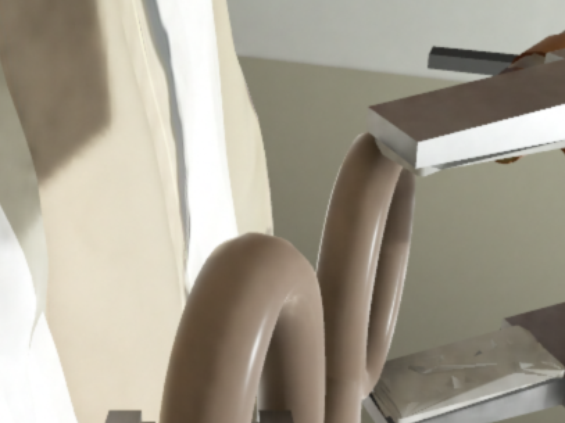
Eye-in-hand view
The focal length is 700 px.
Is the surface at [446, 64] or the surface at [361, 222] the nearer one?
I'd say the surface at [361, 222].
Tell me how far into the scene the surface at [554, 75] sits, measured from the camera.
That's 12.4 cm.
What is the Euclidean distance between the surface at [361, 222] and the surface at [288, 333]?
It comes to 3.0 cm.
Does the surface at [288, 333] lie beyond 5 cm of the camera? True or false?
True
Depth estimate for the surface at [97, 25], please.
Roughly 29.6 cm from the viewpoint.
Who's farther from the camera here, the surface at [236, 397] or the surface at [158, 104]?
My answer is the surface at [158, 104].
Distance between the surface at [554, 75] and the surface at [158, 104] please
About 24.6 cm.
